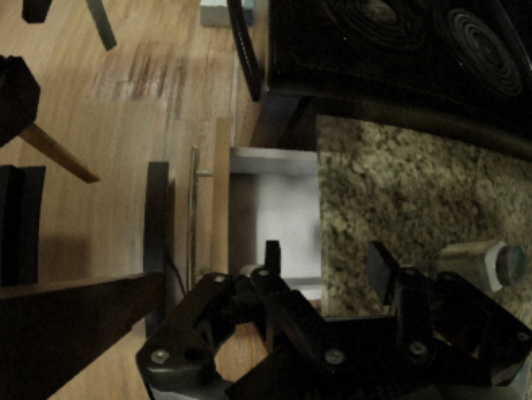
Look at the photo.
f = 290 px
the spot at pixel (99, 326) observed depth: 36.3 cm.
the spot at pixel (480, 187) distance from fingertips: 36.2 cm.
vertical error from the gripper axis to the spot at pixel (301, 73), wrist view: Up 12.8 cm.
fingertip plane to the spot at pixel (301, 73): 13.7 cm.
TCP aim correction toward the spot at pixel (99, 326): Left 29.6 cm, down 19.2 cm.
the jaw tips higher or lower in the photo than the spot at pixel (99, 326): Higher.
